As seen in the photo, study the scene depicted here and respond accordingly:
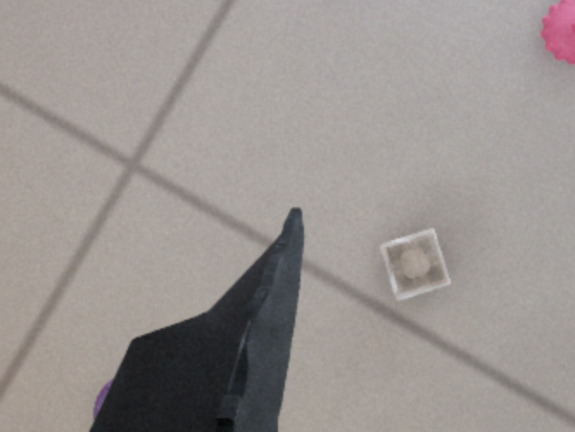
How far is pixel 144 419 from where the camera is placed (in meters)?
0.08

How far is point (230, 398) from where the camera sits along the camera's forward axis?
79mm

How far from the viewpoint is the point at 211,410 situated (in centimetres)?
7.9

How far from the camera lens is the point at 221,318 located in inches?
3.62

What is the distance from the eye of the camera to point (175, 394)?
81 mm

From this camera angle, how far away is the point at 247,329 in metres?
0.09

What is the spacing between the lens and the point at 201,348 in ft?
0.28

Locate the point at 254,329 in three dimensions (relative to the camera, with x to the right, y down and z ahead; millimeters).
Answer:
(-3, 12, 93)

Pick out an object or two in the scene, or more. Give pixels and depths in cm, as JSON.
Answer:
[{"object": "white square block", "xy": [411, 268], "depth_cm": 32.2}]

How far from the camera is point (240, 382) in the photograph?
8.3cm
